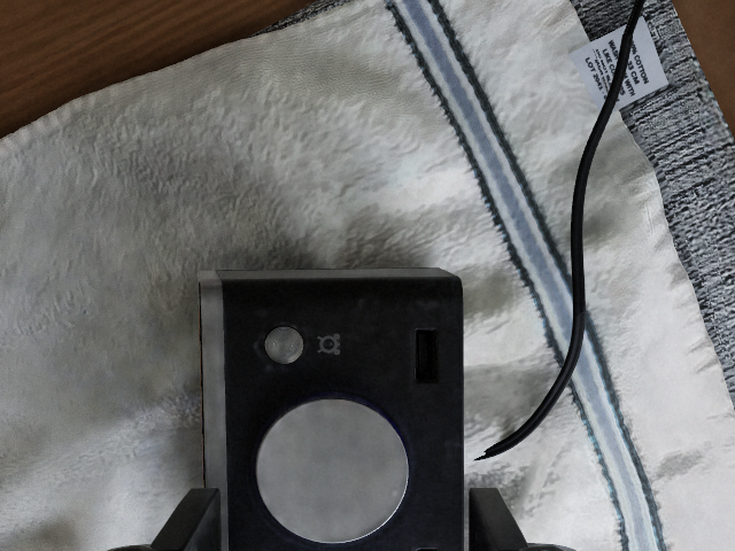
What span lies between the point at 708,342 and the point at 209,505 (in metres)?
0.181

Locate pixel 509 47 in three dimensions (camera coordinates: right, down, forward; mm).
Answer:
(49, -78, 237)

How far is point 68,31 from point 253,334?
0.141 metres

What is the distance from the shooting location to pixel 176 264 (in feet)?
0.790

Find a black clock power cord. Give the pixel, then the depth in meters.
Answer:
(523, 435), 0.233 meters

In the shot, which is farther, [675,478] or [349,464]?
[675,478]

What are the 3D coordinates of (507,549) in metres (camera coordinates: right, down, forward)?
(0.027, 0.053, 0.133)

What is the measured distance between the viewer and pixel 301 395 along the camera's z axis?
7.05 inches

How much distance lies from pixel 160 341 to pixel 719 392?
0.198 metres

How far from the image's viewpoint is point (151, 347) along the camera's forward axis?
241mm

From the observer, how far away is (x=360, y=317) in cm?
17.8

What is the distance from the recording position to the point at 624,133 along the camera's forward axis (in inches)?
9.41

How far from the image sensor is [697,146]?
244 mm

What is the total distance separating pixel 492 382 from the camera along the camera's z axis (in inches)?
9.56

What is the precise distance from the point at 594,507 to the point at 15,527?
20.6cm

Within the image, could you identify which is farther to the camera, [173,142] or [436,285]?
[173,142]

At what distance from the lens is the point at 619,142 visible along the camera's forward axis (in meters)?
0.239

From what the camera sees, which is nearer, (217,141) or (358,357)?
(358,357)
